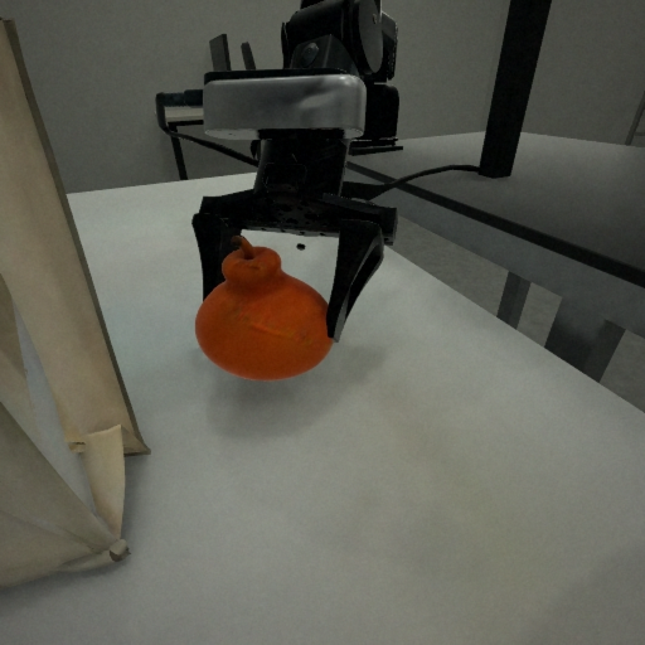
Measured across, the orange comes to 8.2 cm.
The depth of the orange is 21.2 cm.
